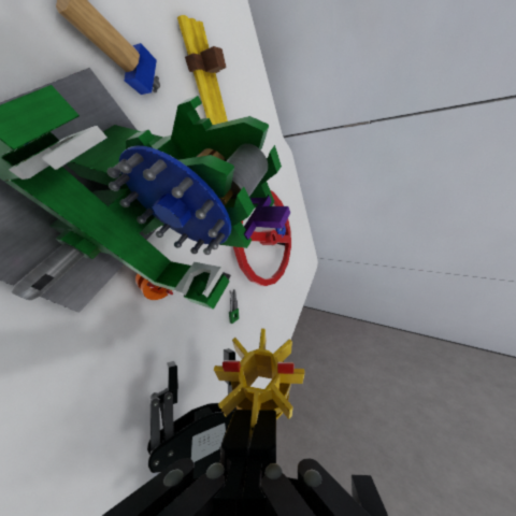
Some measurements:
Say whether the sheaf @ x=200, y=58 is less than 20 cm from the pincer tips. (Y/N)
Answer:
N
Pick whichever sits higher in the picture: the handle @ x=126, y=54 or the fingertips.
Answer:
the handle @ x=126, y=54
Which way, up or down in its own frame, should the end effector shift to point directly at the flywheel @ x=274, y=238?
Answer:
up
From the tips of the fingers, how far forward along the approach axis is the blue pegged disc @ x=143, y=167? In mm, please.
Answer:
8
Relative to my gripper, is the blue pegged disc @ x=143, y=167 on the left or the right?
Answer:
left
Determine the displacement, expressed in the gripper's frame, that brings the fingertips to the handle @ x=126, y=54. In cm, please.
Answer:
left by 11.0, up by 23.5, forward by 4.6
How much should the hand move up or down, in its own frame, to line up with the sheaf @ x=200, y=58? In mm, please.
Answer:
up by 298
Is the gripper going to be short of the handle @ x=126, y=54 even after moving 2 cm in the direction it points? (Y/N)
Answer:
Y
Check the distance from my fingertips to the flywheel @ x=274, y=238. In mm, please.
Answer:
316
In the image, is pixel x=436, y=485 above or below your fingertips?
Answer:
below
